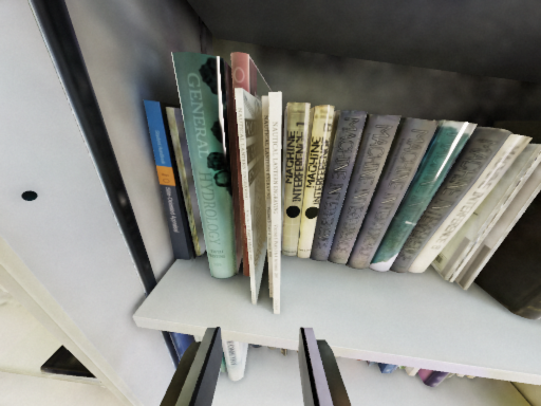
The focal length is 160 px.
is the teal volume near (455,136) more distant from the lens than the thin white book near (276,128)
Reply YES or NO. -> YES
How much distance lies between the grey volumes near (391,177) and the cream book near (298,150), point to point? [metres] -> 0.138 metres
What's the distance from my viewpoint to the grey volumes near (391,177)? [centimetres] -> 22.3 centimetres
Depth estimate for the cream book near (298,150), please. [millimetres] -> 219 millimetres
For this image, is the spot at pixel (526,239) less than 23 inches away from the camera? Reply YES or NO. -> YES
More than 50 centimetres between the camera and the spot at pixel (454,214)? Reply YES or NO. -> NO
